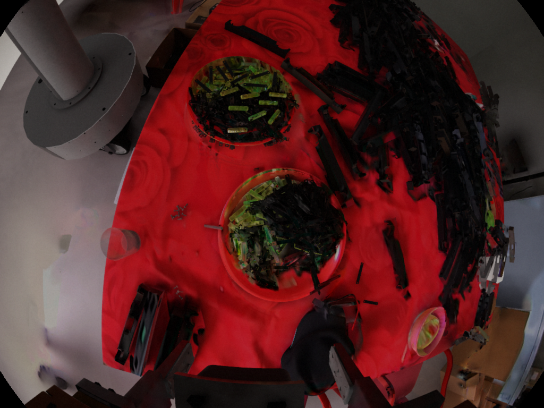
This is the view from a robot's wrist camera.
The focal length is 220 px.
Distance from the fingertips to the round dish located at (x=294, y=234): 31 centimetres.
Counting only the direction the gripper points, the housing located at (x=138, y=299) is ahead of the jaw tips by 23 centimetres.
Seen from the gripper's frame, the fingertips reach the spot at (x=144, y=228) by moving 24 centimetres left, 5 centimetres up and 26 centimetres forward.
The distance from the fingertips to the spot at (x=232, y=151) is 39 centimetres.
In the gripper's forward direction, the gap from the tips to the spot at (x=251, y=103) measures 29 centimetres.
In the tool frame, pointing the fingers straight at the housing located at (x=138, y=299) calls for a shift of 25 centimetres left and 8 centimetres down.
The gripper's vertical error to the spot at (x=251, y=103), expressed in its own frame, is 30 centimetres up.
